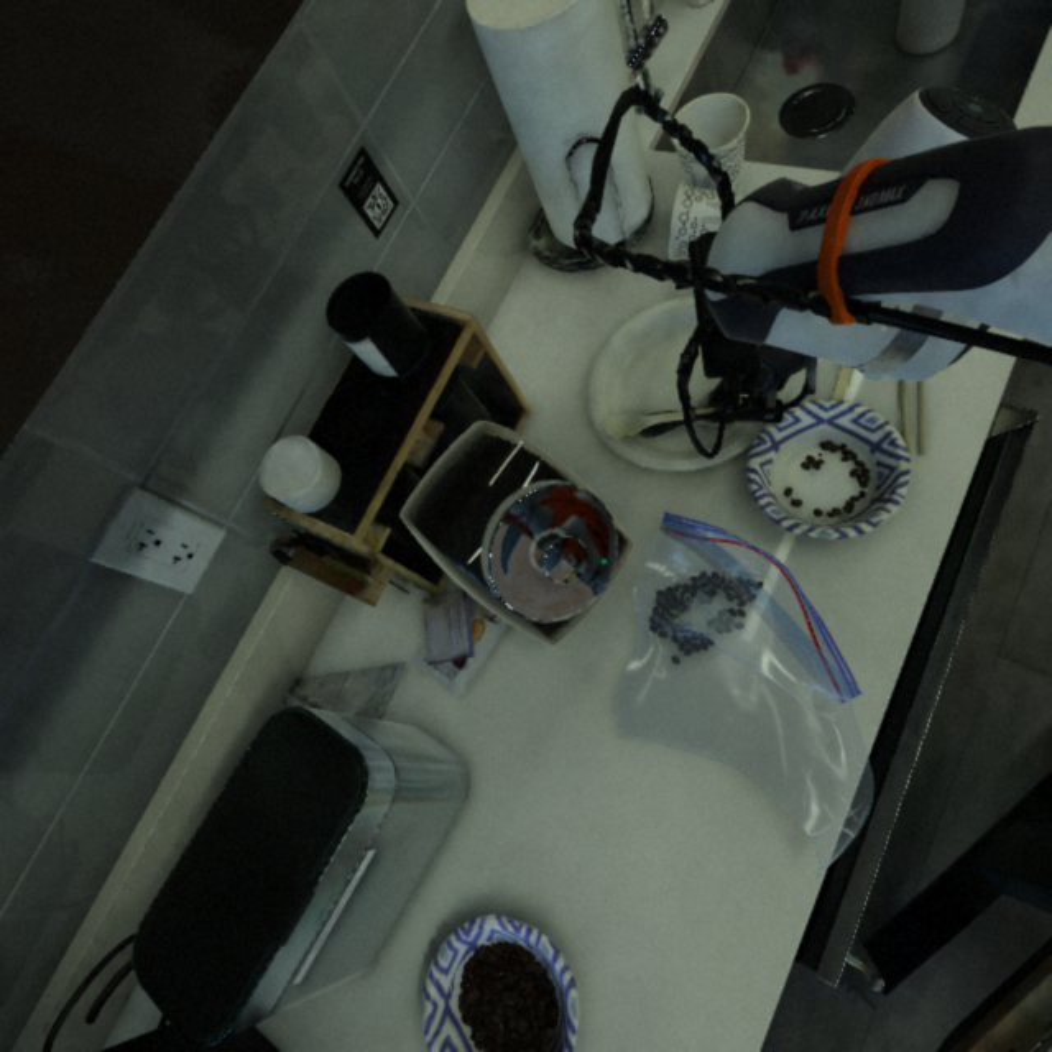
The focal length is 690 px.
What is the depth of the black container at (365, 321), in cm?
65.1
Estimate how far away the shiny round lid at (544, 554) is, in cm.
61.8
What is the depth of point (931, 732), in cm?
135.6
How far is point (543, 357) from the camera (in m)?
0.893
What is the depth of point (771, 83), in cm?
114.0
